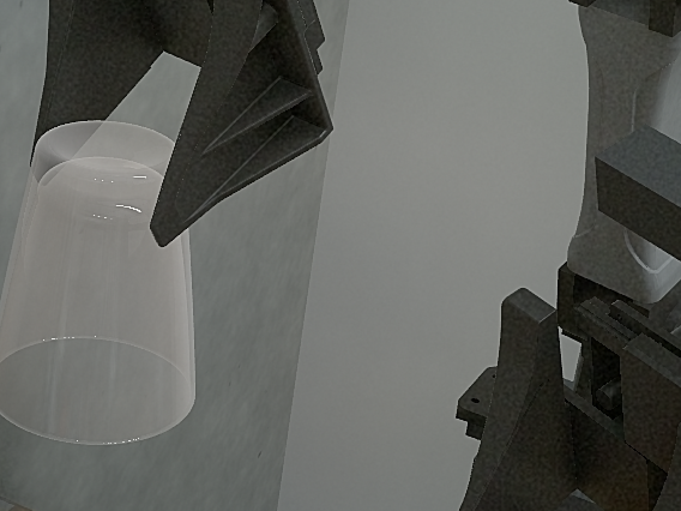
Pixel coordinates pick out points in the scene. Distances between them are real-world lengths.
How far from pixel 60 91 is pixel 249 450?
4.348ft

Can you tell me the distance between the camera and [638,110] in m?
0.971

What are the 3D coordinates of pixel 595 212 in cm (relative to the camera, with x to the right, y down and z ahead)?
(15.3, -2.6, 103.7)

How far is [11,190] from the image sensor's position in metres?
1.336

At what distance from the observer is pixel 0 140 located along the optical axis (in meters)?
1.300

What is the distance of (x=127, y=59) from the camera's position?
686 mm

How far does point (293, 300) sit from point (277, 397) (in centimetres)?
12.5

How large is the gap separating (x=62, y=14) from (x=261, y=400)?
131.1 centimetres

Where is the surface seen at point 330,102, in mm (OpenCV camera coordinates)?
(-11, -164, 1848)

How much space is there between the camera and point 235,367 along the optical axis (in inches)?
72.54

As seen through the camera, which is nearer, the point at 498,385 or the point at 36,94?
the point at 498,385

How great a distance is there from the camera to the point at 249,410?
191.7cm

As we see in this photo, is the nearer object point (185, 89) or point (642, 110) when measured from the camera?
point (642, 110)

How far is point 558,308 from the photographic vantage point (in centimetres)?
109.7

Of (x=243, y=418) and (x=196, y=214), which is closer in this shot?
(x=196, y=214)

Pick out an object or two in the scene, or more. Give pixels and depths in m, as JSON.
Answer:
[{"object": "translucent cup", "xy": [85, 271], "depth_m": 0.632}]

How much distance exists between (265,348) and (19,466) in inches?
18.32

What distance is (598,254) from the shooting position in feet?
3.449
